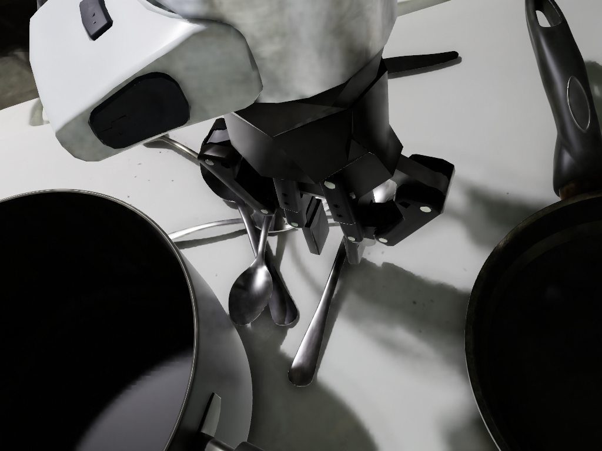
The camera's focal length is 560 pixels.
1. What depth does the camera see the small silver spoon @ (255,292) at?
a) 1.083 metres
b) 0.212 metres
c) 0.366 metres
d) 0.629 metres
c
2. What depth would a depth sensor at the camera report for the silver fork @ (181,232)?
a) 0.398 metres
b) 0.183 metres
a
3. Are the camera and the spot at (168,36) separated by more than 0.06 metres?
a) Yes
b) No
a
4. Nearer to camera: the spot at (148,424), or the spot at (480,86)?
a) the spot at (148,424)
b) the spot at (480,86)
a
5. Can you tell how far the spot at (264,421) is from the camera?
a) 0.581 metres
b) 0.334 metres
b
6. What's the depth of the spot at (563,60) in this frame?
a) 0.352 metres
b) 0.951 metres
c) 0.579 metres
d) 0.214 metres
a
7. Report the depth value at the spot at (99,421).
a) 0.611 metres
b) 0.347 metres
b
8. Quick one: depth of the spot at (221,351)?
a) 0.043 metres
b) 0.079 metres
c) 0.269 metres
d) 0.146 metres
c
